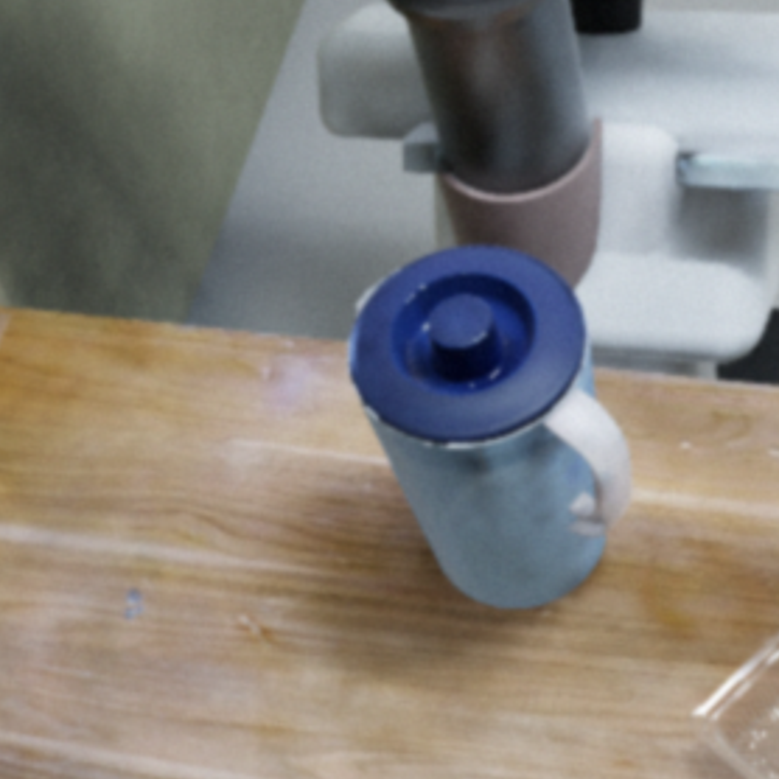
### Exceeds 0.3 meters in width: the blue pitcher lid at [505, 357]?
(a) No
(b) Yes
(a) No

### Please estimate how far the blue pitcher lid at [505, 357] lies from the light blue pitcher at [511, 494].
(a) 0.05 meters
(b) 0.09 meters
(b) 0.09 meters

